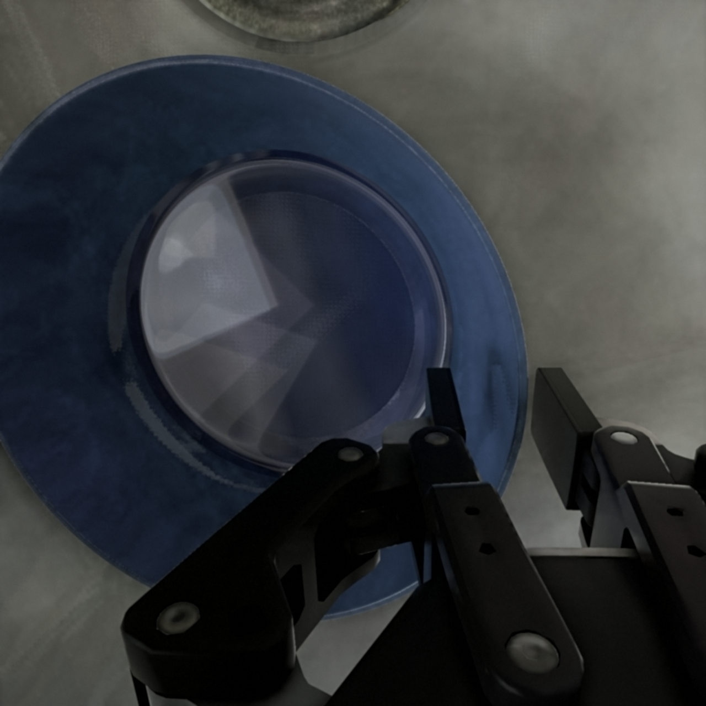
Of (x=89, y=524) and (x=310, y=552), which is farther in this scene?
(x=89, y=524)

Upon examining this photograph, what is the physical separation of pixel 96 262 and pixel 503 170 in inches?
5.80

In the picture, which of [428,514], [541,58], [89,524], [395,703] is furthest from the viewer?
[89,524]

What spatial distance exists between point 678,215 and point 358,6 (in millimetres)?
123

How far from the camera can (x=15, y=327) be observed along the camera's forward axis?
19.7 cm

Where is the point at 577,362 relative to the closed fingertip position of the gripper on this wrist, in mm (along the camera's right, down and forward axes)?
(42, -10, 43)

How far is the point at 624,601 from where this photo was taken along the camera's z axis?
0.086 metres

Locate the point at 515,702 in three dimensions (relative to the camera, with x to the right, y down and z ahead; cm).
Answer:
(1.8, 3.9, 6.6)

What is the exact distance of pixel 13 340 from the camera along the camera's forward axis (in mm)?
197

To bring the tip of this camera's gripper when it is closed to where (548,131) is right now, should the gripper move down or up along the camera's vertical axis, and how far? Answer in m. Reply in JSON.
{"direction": "up", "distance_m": 0.084}

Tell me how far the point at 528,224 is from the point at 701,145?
0.055 m

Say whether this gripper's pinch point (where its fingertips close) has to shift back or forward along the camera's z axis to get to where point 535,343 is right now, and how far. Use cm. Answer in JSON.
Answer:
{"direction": "forward", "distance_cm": 4.5}

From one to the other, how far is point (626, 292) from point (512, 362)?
2.78 inches

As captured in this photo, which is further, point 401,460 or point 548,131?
point 548,131

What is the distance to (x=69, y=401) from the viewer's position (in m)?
0.216

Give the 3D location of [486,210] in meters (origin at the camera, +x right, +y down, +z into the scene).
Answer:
(0.045, -0.049, 0.202)

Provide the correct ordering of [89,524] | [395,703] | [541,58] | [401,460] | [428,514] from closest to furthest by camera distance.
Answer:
1. [395,703]
2. [428,514]
3. [401,460]
4. [541,58]
5. [89,524]

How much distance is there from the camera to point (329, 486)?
0.110 metres

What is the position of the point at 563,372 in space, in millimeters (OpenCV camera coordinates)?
(57, 5, 160)

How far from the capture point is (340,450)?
121mm

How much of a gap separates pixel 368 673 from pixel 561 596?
31 millimetres

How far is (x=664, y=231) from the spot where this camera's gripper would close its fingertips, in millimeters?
84

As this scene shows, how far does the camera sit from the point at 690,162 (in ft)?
0.603

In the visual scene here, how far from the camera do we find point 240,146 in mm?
198

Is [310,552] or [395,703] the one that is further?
[310,552]

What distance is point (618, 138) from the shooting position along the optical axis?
18.6 centimetres

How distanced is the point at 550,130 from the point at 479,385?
0.085 meters
